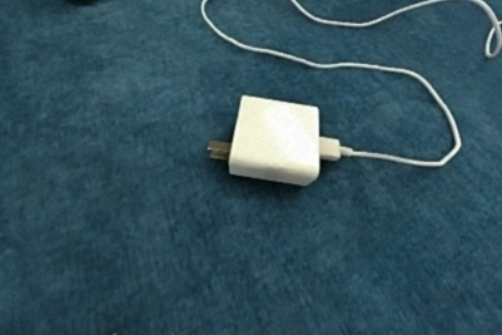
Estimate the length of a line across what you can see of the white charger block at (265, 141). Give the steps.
Real size: about 5.1 cm
Opposite edges: (260, 179), (272, 100)
Apparent size = sqrt((272 - 260)^2 + (179 - 100)^2) = 80 px
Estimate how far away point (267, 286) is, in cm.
10.3
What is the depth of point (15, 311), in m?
0.091
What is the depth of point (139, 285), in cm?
9.9
